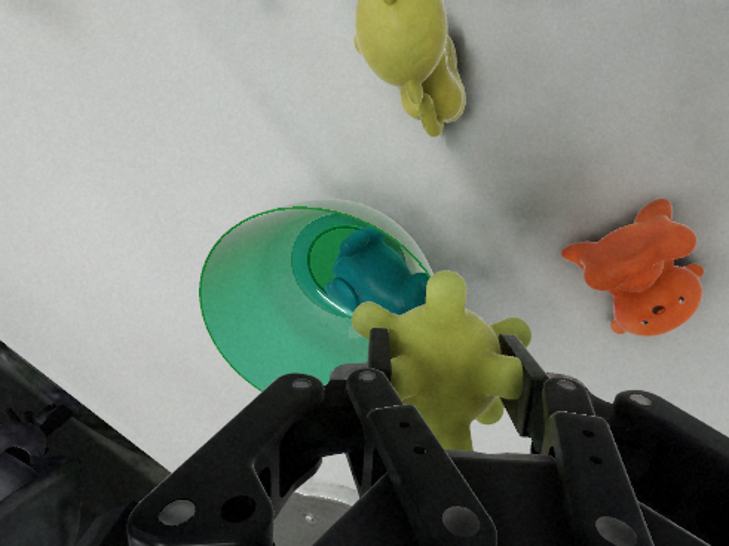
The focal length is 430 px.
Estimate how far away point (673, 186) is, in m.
0.255
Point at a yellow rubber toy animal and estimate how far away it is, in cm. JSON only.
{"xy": [403, 52], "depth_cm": 17.5}
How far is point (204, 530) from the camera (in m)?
0.070
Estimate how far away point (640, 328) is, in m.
0.273
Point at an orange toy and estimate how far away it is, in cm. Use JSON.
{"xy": [631, 273], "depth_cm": 23.8}
